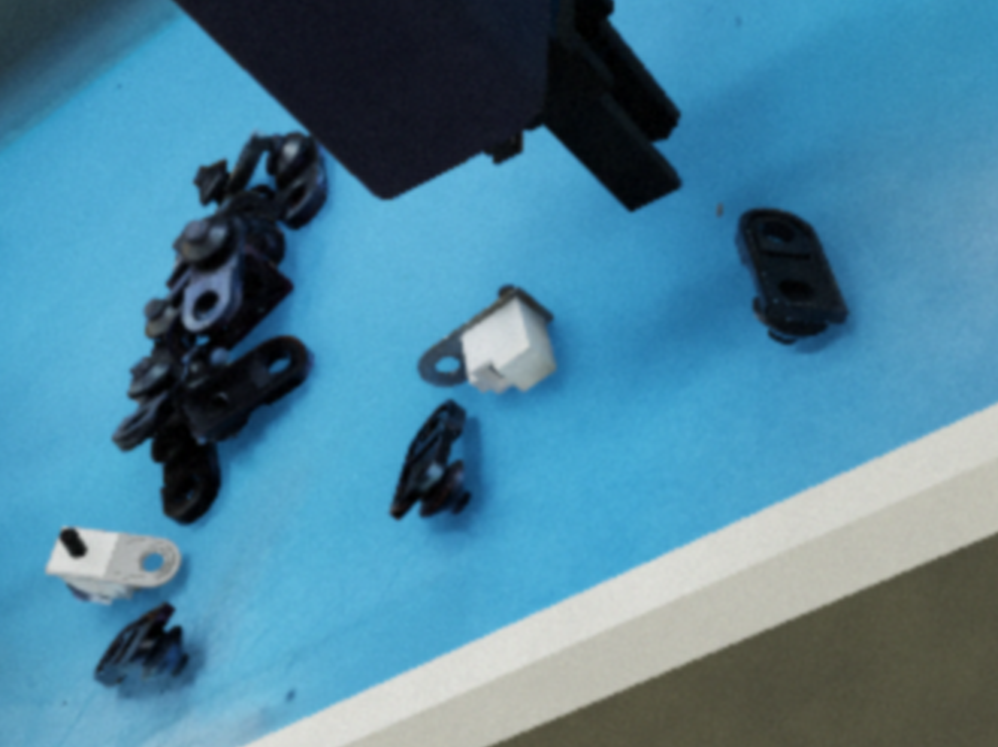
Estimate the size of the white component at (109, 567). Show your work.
Physical size ≈ 4.0 cm
Edge pixels: (48, 560), (175, 575)
Apparent size = sqrt((175 - 48)^2 + (575 - 560)^2) = 128 px
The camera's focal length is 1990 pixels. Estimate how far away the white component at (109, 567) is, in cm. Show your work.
Distance = focal length * physical size / apparent size = 1990 * 4.0 / 128 = 62.2 cm
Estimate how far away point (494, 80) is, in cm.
40.3
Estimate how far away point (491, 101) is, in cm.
40.6
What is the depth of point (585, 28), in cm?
49.7
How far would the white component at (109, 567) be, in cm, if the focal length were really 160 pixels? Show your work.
Distance = focal length * physical size / apparent size = 160 * 4.0 / 128 = 5.0 cm
